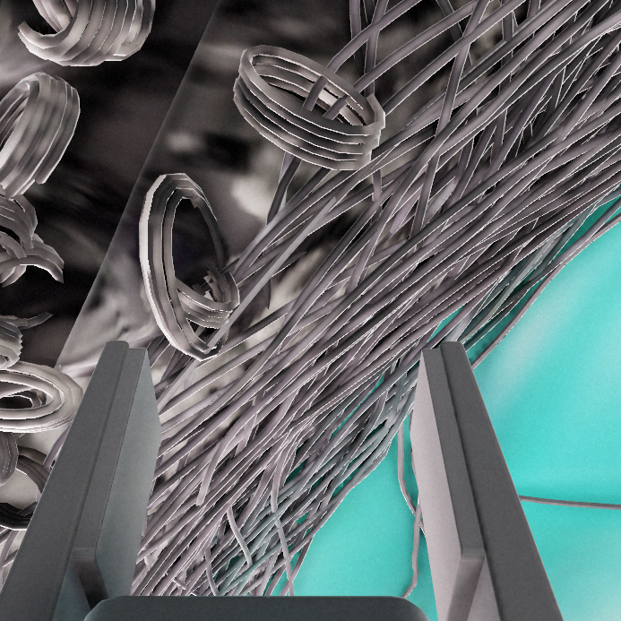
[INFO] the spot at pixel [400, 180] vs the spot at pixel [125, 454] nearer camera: the spot at pixel [125, 454]
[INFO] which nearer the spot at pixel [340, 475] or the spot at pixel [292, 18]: the spot at pixel [292, 18]
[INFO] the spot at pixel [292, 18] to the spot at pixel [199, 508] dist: 8.8 inches
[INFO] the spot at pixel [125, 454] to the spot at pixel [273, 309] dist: 6.9 inches
